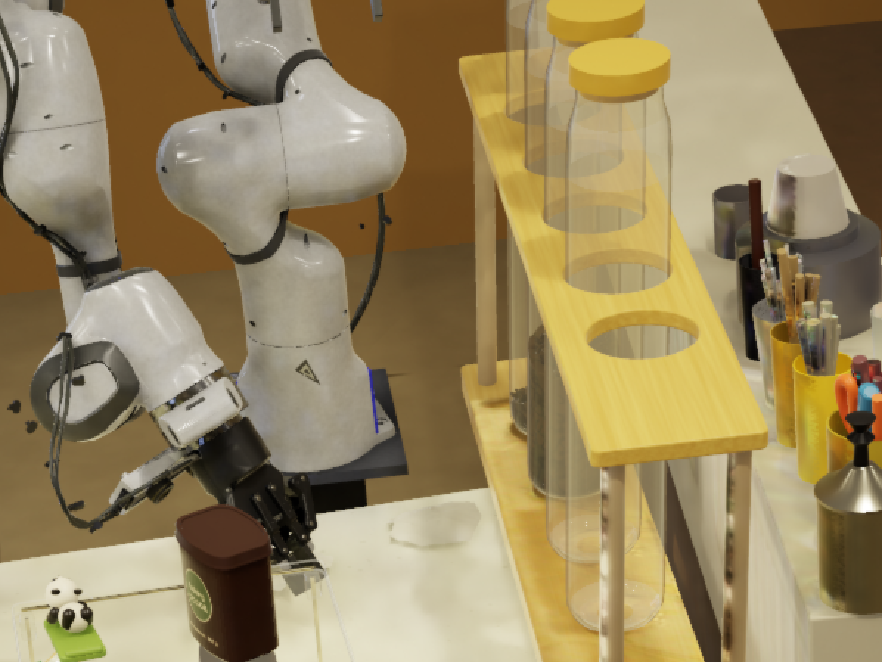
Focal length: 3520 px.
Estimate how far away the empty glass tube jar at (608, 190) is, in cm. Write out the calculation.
True span ≈ 9.4 cm
Edge pixels: (565, 190), (671, 190)
Span in pixels = 671 - 565 = 106 px
Depth = focal length · true span / span in pixels = 3520 · 9.4 / 106 = 312.2 cm
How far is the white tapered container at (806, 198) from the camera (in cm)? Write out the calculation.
True span ≈ 6.7 cm
Edge pixels: (771, 196), (842, 196)
Span in pixels = 842 - 771 = 71 px
Depth = focal length · true span / span in pixels = 3520 · 6.7 / 71 = 332.2 cm
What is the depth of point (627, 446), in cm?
288.5
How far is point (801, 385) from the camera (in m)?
3.115
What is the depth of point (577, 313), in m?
3.117
